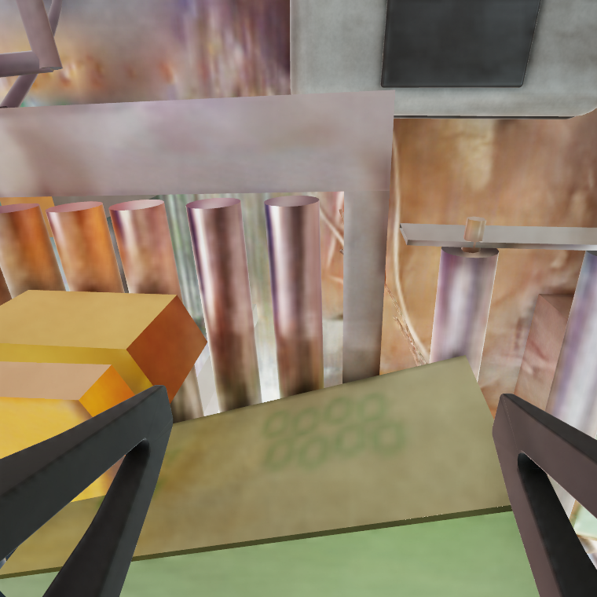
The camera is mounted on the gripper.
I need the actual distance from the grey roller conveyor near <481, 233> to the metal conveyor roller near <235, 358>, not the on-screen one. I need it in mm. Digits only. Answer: 146
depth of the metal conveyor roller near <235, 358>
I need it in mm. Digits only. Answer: 235
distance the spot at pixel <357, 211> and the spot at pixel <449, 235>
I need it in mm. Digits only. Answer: 54
